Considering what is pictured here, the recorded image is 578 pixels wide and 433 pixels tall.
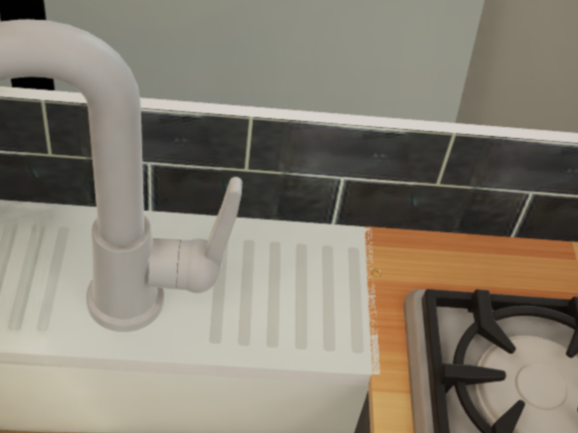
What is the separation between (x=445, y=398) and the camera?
0.554 metres

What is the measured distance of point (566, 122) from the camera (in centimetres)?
141.1

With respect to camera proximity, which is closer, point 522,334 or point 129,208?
point 129,208

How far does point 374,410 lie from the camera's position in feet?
1.866

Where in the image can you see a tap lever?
(197, 254)

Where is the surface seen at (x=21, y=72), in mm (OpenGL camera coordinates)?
(-124, 67, -431)

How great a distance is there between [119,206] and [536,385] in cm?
27.2

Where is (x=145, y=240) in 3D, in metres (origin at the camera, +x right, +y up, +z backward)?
(-0.084, -0.014, -0.544)

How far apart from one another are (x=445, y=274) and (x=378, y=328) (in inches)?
2.69

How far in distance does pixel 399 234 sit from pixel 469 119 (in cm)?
78.8

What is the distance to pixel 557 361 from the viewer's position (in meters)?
0.583

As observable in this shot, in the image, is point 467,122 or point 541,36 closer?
point 541,36

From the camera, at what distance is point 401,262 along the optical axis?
645mm

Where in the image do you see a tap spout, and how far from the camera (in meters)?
(14, 59), 0.425 meters

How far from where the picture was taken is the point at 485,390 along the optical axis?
565 mm

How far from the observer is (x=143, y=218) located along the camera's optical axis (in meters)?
0.540

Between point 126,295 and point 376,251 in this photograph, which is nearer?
point 126,295

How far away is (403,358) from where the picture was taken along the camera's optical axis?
1.953ft

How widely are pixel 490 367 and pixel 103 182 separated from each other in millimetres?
261
